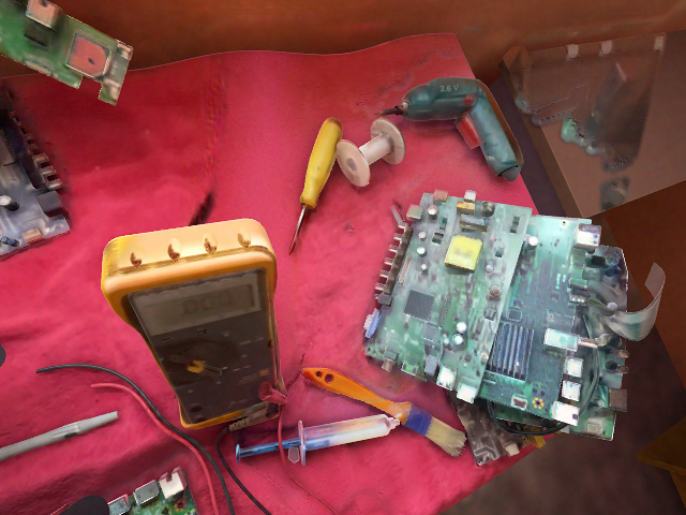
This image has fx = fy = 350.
Operator: the depth at the green circuit board @ [55, 33]? Say it as you would aloud.
Robot: Two hundred fifty-nine millimetres
Operator: whats closer to the camera the teal cordless screwdriver @ [463, 104] or the syringe @ [371, 430]
Robot: The syringe
Operator: Quick sanity check: point [9, 368] more than 200 millimetres out from the camera?
Robot: Yes
